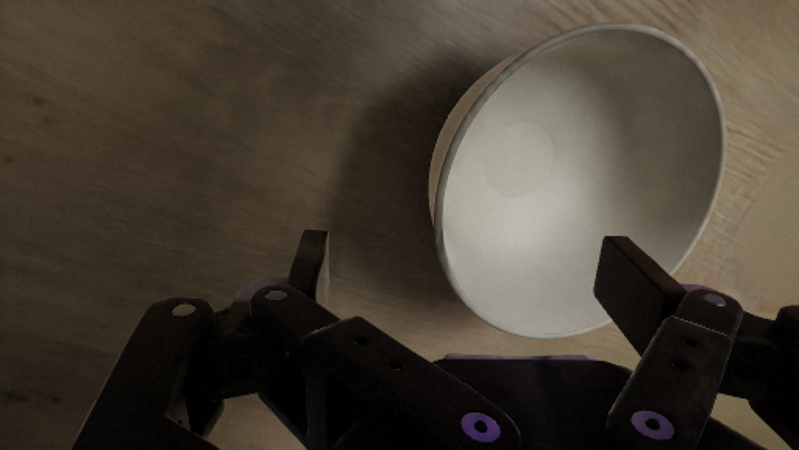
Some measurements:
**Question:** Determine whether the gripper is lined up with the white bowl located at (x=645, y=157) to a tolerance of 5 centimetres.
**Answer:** Nope.

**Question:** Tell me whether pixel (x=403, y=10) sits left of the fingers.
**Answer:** Yep.

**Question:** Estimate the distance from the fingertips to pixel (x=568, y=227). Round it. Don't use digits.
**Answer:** Fifteen centimetres.

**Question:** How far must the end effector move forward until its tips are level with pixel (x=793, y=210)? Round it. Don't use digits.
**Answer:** Nineteen centimetres.

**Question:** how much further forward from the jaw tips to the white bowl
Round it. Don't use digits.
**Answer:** Eleven centimetres.

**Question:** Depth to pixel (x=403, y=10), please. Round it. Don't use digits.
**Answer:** Twenty-five centimetres.

